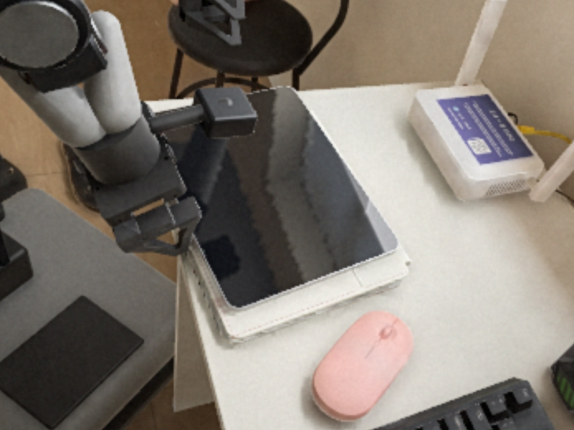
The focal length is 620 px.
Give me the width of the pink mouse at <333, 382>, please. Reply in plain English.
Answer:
The width across the pink mouse at <333, 382> works out to 57 millimeters.
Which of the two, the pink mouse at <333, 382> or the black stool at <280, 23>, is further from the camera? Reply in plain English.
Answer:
Of the pink mouse at <333, 382> and the black stool at <280, 23>, the more remote from the camera is the black stool.
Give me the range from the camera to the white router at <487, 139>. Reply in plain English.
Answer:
Relative to the camera, the white router at <487, 139> sits at a depth of 726 millimeters.
